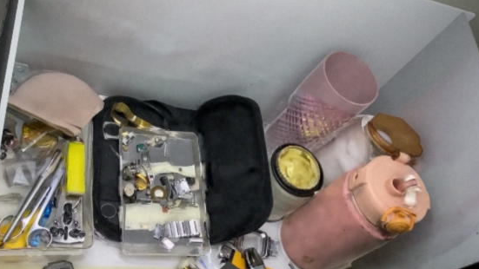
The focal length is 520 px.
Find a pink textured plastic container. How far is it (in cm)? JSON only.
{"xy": [310, 105], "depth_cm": 64.0}
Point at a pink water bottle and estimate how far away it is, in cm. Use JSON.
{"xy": [329, 237], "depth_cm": 63.0}
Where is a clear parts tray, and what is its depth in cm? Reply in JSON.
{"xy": [182, 144], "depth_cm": 71.3}
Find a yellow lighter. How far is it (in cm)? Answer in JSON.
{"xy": [73, 156], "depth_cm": 62.8}
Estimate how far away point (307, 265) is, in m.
0.69
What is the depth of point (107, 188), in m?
0.65
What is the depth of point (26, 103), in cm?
60.4
